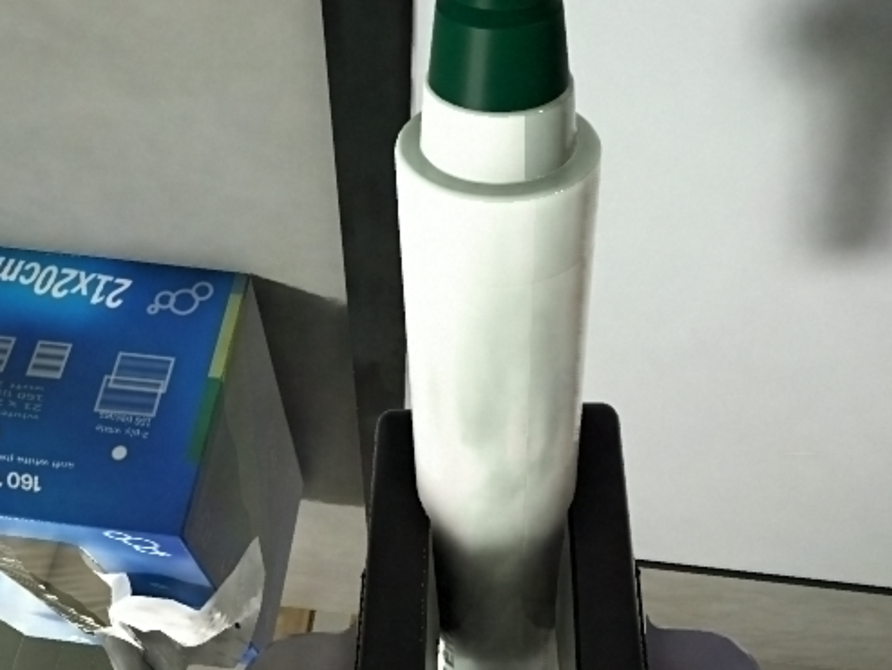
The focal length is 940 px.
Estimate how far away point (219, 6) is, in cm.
22.7
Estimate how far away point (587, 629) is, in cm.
9.5
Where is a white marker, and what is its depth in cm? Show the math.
Pixel: (514, 433)
Edge pixels: (402, 268), (593, 268)
Size in pixels = 593 - 402 = 191 px
Physical size: about 1.7 cm
Depth = focal length * physical size / size in pixels = 940 * 1.7 / 191 = 8.4 cm
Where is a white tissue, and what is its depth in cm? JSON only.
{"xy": [147, 634], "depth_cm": 39.7}
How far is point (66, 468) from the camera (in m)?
0.291
